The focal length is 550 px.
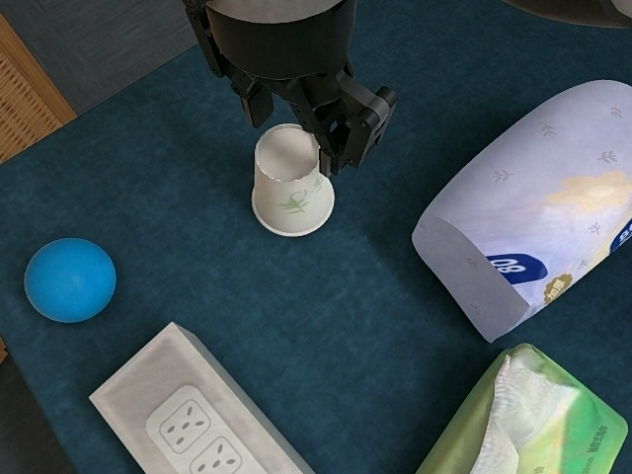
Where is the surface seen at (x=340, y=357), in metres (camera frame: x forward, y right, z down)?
(0.446, 0.020, 0.098)

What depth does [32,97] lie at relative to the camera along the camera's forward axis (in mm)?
913

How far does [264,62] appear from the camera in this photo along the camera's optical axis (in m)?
0.262

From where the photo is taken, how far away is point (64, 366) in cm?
44.4

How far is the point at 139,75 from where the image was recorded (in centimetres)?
145.7

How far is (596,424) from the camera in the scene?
0.374 meters

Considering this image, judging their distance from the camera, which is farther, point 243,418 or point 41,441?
point 41,441

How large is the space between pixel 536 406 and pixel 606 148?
18.6 cm

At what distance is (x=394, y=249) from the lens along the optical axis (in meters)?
0.478

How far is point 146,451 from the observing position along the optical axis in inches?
14.41

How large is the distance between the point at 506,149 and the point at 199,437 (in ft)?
0.970

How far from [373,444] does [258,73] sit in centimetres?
29.4

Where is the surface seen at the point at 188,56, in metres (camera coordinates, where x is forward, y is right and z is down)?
(0.551, -0.130, -0.182)

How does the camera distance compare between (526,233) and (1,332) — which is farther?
(1,332)

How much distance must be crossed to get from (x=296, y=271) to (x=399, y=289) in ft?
0.292

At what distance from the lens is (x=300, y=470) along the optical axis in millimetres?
363

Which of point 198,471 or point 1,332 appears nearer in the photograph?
point 198,471

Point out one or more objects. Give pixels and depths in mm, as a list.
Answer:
- lavender tissue pack [550,203]: 377 mm
- white paper cup [288,159]: 420 mm
